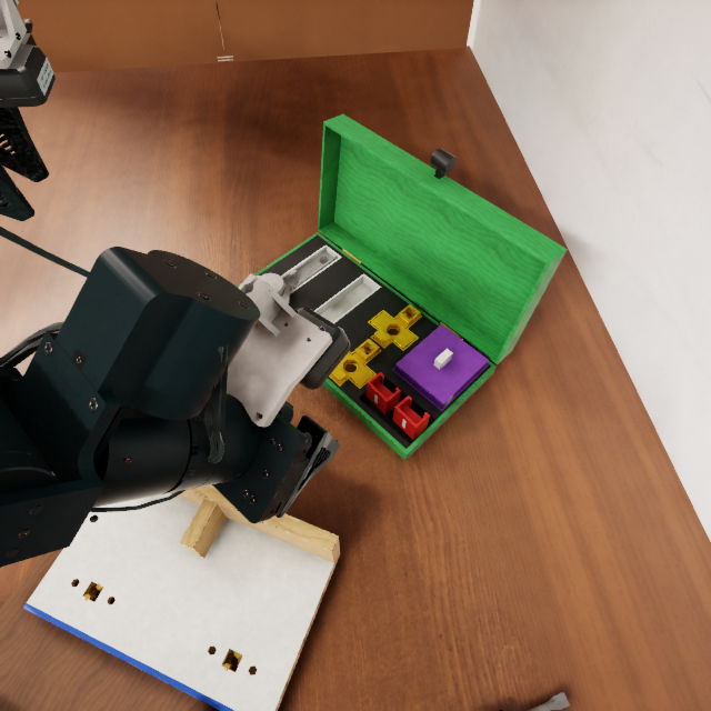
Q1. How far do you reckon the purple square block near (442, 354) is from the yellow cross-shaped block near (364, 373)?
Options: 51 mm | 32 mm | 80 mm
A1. 80 mm

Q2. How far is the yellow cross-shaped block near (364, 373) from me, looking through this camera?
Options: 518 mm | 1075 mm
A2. 518 mm

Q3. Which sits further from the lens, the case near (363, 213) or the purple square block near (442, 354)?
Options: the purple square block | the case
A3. the case

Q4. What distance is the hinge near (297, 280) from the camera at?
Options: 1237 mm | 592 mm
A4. 592 mm

